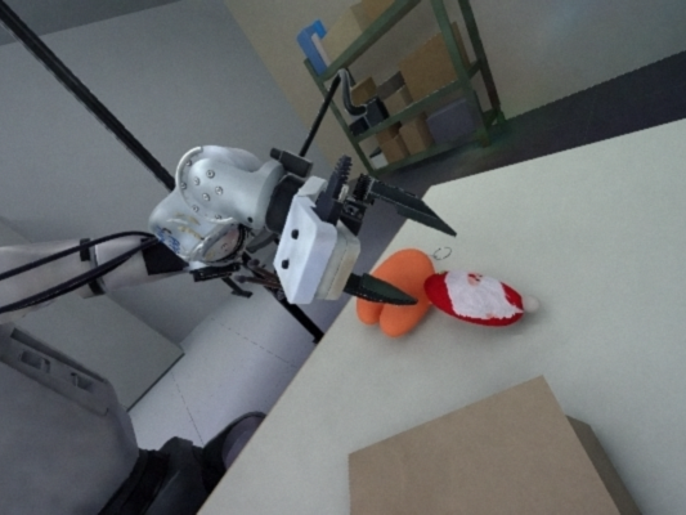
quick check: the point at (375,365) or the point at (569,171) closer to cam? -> point at (375,365)
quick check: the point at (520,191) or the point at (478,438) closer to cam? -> point at (478,438)
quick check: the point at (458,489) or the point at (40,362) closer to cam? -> point at (458,489)
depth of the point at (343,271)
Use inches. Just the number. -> 5.9
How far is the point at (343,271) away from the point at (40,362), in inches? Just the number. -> 15.7
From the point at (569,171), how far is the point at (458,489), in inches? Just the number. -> 14.5
